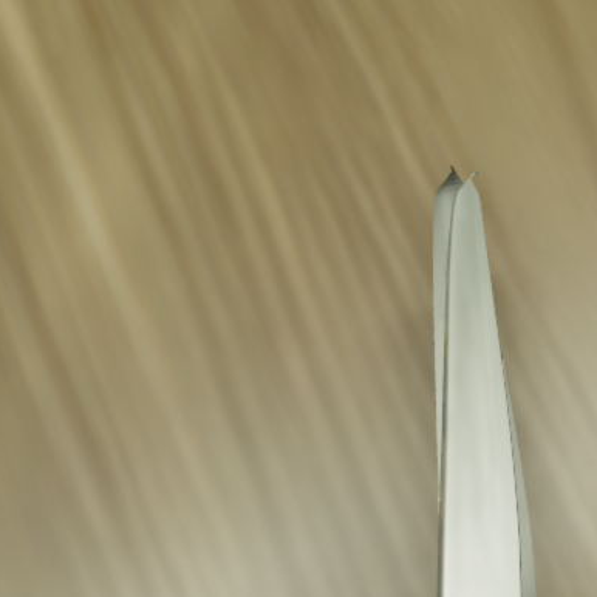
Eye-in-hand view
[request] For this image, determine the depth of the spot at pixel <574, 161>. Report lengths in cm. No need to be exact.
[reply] Somewhere near 25cm.
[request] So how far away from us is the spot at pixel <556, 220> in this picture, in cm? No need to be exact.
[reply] Looks like 24cm.
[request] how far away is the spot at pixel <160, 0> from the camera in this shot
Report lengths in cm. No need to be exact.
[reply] About 27cm from the camera.
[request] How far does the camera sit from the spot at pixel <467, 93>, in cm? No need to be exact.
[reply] Somewhere near 25cm.
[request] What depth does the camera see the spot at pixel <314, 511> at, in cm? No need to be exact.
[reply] It's roughly 22cm from the lens.
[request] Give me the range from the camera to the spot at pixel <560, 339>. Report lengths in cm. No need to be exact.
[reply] Roughly 23cm from the viewpoint.
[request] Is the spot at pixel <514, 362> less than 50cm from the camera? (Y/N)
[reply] Y.
